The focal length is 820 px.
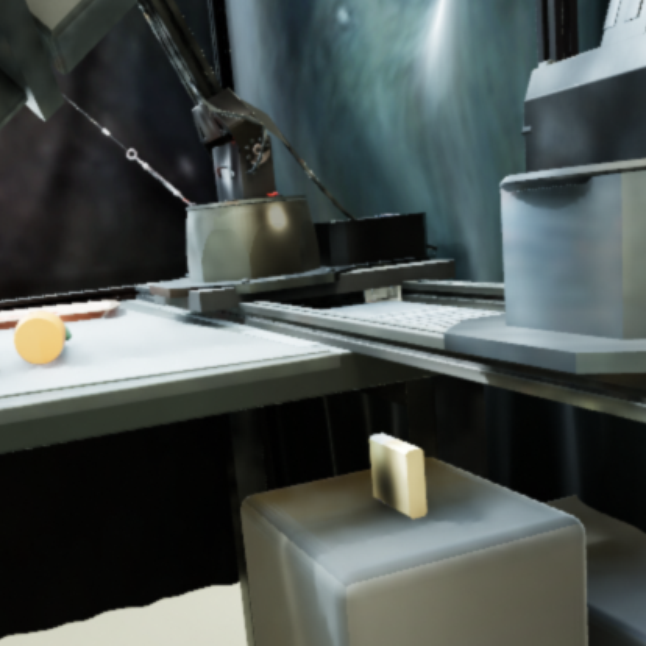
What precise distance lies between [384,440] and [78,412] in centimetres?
19.6

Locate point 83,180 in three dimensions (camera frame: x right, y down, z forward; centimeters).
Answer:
(-35.0, -20.5, 120.7)

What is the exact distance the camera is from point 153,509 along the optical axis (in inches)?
50.93

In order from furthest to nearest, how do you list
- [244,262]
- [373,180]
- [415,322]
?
[373,180], [244,262], [415,322]

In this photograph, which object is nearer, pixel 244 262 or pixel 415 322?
pixel 415 322

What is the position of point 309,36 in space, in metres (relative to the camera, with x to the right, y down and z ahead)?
(-0.018, -0.346, 1.044)

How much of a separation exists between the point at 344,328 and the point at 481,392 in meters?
0.206

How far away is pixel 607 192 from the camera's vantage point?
33.2 centimetres

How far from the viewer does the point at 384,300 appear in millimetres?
834

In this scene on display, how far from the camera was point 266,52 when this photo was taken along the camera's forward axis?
1114 millimetres

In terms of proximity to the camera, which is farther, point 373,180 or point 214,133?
point 373,180

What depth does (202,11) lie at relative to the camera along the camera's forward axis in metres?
1.263

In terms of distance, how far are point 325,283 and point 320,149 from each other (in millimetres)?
321

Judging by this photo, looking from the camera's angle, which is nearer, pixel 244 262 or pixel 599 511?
pixel 599 511

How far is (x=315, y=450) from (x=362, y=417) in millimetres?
157

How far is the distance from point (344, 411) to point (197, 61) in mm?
535

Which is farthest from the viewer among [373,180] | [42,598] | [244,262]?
[42,598]

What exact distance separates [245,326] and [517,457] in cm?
29.1

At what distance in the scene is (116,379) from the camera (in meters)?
0.505

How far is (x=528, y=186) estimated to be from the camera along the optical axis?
14.21 inches

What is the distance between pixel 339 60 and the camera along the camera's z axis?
101.7cm

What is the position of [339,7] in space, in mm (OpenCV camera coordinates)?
(18, -370, 1017)

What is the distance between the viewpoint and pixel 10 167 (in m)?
1.164
